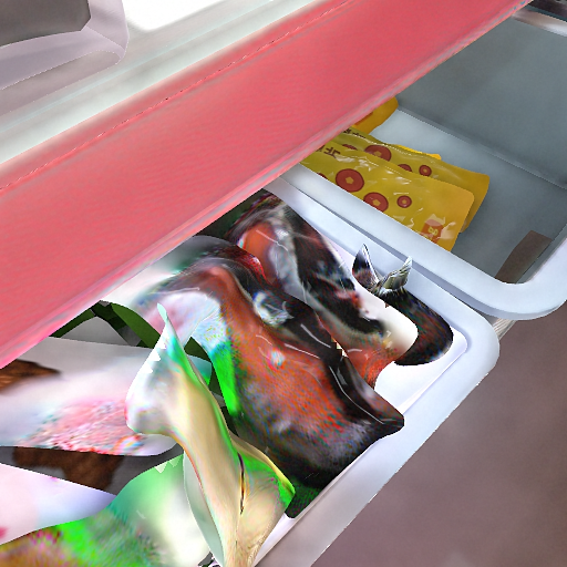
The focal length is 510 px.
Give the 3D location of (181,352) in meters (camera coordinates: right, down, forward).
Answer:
(-0.035, 0.023, 0.171)

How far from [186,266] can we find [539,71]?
351 mm

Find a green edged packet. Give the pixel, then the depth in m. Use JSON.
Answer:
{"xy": [219, 501], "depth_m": 0.165}

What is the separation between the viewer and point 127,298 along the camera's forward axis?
208 millimetres

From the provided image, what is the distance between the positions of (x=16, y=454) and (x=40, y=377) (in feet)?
0.114

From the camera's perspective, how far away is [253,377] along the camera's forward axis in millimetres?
225

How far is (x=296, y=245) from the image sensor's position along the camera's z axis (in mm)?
257

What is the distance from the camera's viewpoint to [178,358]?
0.554 feet

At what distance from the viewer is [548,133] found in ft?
1.417

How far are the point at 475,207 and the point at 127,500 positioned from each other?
343 millimetres

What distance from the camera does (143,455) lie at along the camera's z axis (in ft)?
0.712

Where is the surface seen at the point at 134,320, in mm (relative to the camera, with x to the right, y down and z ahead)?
(-79, 20, 270)

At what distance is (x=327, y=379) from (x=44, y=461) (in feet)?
0.408

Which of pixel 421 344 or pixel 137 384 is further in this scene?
pixel 421 344

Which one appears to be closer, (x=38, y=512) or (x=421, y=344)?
(x=38, y=512)

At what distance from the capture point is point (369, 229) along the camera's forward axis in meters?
0.281

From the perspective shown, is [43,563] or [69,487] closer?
[43,563]

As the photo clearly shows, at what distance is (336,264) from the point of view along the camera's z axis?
0.853 feet
